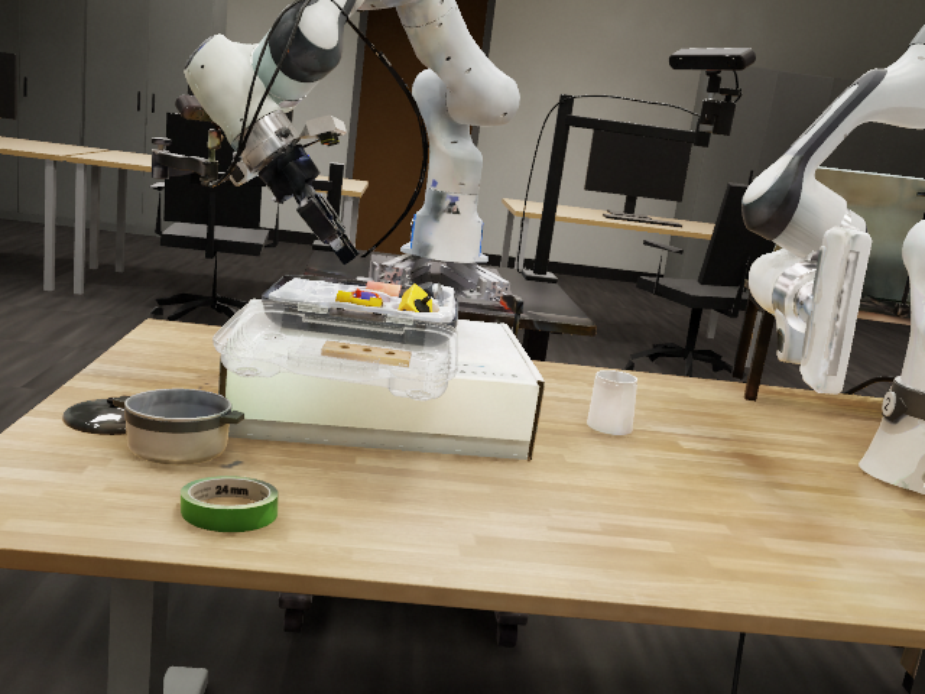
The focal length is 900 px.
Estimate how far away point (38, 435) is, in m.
1.103
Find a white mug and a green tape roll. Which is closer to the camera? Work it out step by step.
White mug: at (613, 420), depth ≈ 137.4 cm
Green tape roll: at (221, 518), depth ≈ 91.6 cm
Comparison: 91.6 < 137.4
Answer: green tape roll
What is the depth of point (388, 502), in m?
1.043
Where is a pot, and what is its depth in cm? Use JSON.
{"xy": [204, 422], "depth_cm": 105.9}
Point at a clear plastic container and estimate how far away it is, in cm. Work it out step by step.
Pixel: (244, 339)
Endpoints: (229, 319), (458, 349)
Span in pixels = √((458 − 229)² + (349 − 319)²) = 231 px
Actual span ≈ 30.1 cm
Depth = focal length × actual span ÷ span in pixels = 900 × 30.1 ÷ 231 = 117.3 cm
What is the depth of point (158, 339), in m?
1.582
